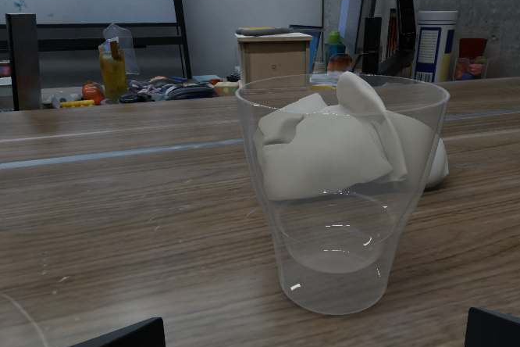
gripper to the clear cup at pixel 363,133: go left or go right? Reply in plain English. In this image, the clear cup at pixel 363,133 sits on the gripper's right.
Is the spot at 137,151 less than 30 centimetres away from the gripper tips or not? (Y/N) N
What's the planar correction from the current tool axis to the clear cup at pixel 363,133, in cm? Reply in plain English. Aligning the claw with the clear cup at pixel 363,133 in the tool frame takes 1.8 centimetres right and 5.5 centimetres up.
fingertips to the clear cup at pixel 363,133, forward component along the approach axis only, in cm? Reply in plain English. The approach depth from the fingertips to the clear cup at pixel 363,133 is about 3.5 centimetres.
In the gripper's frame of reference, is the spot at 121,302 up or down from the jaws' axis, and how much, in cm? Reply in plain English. For the arm to point straight at the spot at 121,302, its up/down shift in gripper coordinates is 3.8 centimetres down.
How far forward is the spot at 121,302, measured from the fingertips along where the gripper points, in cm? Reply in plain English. Along the gripper's pointing direction, the spot at 121,302 lies ahead of the fingertips by 8.3 centimetres.
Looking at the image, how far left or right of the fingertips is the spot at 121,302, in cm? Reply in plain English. Measured sideways from the fingers, the position of the spot at 121,302 is 10.0 centimetres left.
